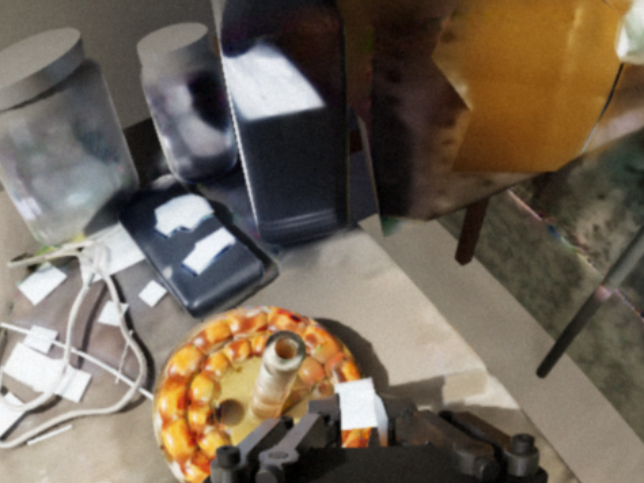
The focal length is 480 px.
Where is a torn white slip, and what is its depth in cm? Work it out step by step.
Location: (182, 207)
Edge pixels: (157, 220), (209, 205)
Size in pixels = √((209 - 157)² + (220 - 205)²) = 54 px
Physical size ≈ 4.5 cm
Depth = focal length × physical size / size in pixels = 480 × 4.5 / 54 = 40.0 cm
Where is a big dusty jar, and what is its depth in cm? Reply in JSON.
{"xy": [79, 163], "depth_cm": 32.5}
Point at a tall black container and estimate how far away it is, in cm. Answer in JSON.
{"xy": [275, 76], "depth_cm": 25.6}
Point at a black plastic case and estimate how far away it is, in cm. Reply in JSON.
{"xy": [220, 272], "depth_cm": 34.4}
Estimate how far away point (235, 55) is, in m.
0.24
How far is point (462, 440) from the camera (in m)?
0.13
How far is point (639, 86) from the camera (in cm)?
53.9
